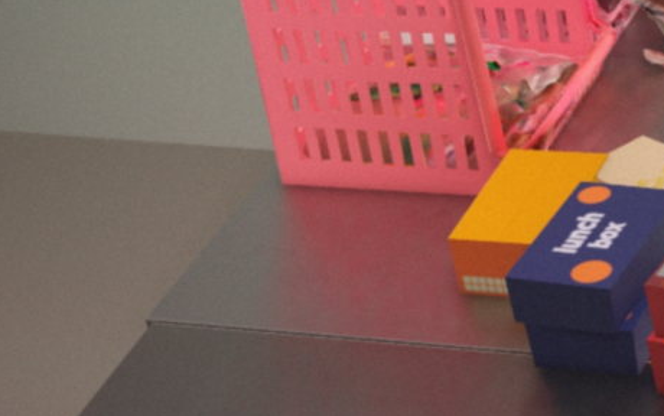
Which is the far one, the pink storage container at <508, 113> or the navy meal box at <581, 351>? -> The pink storage container
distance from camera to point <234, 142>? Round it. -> About 4.9 m
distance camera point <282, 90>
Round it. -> About 3.0 m
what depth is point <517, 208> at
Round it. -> About 2.8 m
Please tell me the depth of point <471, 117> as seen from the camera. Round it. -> About 3.0 m
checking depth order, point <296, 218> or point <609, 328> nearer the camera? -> Point <609, 328>
